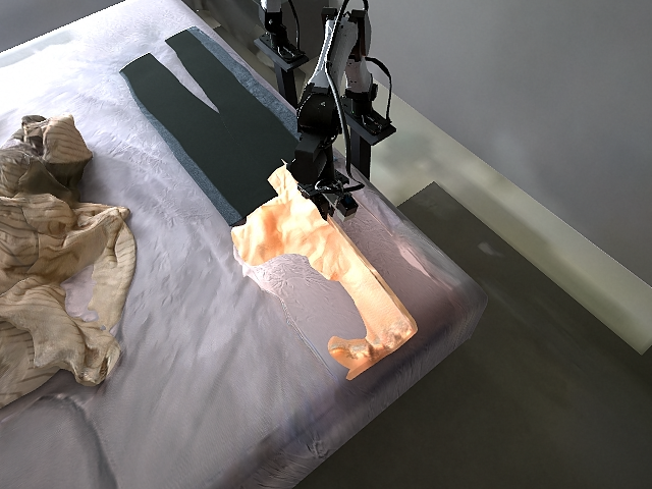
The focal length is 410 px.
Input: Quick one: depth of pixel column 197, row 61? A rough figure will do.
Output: Roughly 1.45 m.
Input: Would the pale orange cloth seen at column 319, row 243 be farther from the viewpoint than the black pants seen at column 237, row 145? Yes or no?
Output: No.
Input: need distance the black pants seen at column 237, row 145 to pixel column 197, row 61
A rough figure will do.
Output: Roughly 0.43 m.
